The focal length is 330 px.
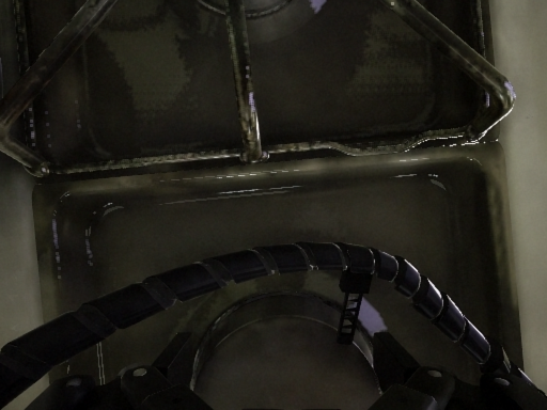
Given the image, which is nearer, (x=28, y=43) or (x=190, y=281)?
(x=190, y=281)

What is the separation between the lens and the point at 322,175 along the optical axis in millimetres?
166

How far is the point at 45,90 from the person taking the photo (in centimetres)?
15.8

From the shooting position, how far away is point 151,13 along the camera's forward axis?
0.177m

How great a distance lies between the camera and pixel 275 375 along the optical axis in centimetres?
14.4

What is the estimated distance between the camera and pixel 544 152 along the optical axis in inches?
6.04

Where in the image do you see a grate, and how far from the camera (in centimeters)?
(484, 79), 12.0 centimeters

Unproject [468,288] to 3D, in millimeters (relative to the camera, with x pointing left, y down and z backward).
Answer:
(-102, 44, -172)

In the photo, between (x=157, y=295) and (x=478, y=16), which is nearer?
(x=157, y=295)

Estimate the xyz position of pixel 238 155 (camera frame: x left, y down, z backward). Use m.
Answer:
(0.016, -0.023, -0.152)

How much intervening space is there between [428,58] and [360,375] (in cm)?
16.3

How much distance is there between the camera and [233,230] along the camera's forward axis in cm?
17.7

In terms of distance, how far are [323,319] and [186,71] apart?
0.146m

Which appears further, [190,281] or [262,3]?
[262,3]

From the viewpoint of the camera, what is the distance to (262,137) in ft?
0.582

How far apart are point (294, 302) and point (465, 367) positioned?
0.331ft

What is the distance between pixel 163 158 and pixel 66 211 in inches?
2.30

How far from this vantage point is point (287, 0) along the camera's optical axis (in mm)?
170
